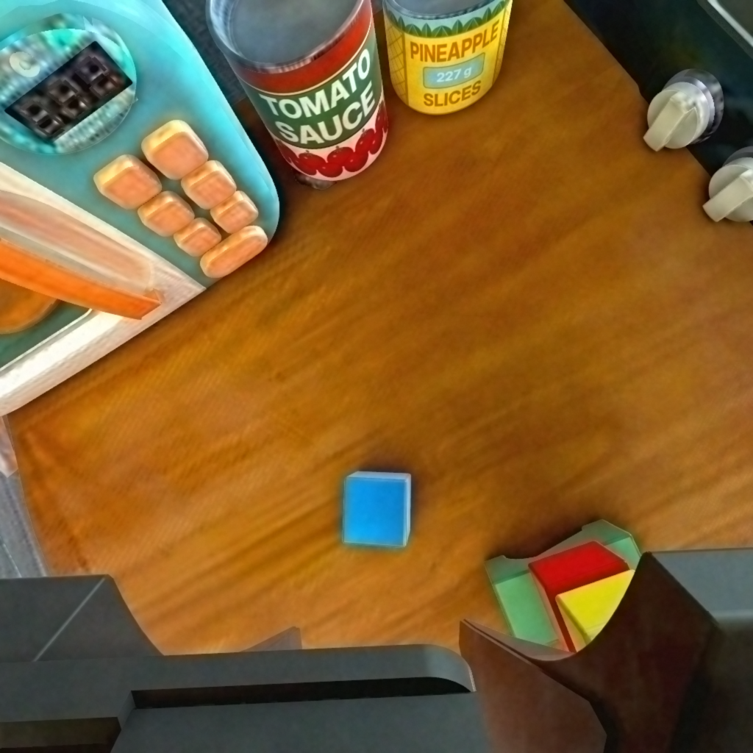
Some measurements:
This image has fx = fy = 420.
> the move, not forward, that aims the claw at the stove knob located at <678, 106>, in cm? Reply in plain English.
Lining up the fingers on the stove knob located at <678, 106> means moving them 14.1 cm right and 18.6 cm up.
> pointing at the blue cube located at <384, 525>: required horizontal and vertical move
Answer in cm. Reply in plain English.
The in-plane displacement between the gripper axis and the blue cube located at <384, 525> amounts to 0.4 cm right and 0.7 cm up.
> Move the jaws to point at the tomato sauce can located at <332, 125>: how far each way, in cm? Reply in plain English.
Aligning the claw with the tomato sauce can located at <332, 125> in the end effector's frame takes 1.9 cm left and 18.0 cm up.
